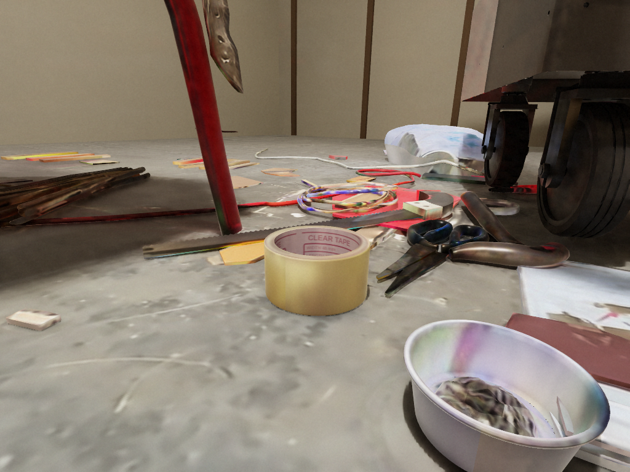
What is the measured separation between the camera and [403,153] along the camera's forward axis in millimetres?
1271

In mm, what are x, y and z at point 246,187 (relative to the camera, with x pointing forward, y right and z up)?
(851, -166, 117)

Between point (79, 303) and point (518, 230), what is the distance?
0.584 m

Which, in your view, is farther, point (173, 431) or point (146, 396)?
point (146, 396)

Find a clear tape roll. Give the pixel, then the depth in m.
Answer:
(314, 284), 0.290 m

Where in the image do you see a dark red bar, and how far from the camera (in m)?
[201, 69], 0.434 m

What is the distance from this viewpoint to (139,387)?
0.217 metres

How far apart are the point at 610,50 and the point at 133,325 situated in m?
0.489

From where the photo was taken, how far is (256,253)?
42.7 cm

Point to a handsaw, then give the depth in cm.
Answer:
[427, 209], 55.3 cm

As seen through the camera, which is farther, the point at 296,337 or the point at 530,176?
the point at 530,176

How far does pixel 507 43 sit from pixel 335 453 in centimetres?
54.9

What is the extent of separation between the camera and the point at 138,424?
0.628 feet

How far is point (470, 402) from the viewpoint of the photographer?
19.1cm

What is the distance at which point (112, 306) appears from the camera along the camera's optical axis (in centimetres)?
30.9

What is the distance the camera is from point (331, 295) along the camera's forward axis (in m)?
0.294

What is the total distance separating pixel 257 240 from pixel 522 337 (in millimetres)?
328

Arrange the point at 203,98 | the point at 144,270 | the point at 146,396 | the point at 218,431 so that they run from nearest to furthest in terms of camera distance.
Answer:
the point at 218,431 < the point at 146,396 < the point at 144,270 < the point at 203,98

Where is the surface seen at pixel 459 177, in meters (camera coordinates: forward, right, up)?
(1.007, 0.413, 0.168)

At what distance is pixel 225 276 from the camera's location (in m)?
0.371
